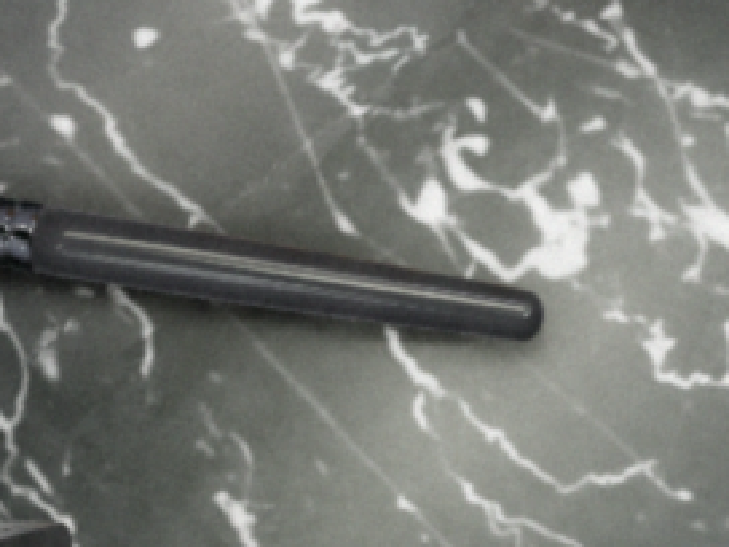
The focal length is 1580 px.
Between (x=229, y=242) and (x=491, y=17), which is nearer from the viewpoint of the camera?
(x=229, y=242)

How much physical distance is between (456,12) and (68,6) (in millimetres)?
88

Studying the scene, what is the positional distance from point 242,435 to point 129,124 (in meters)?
0.075

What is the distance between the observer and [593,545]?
1.086 ft

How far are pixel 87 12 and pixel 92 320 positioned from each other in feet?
0.234

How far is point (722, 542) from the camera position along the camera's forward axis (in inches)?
12.98

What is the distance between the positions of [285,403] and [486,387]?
0.043 meters

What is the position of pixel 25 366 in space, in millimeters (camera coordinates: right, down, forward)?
(-73, 20, 346)

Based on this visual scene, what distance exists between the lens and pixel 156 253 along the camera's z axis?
13.19 inches

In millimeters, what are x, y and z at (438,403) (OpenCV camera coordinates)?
(16, 28, 339)

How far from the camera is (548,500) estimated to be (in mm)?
334

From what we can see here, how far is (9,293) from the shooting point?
350 mm

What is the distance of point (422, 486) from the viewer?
33.6cm

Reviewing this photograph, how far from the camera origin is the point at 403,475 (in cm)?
33.6

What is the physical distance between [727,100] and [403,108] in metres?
0.073

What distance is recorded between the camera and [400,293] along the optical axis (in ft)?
1.090

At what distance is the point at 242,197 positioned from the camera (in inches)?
13.86

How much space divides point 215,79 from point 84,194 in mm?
39

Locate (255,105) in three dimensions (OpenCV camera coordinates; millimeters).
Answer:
(-24, -37, 357)

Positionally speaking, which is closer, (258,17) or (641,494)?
(641,494)
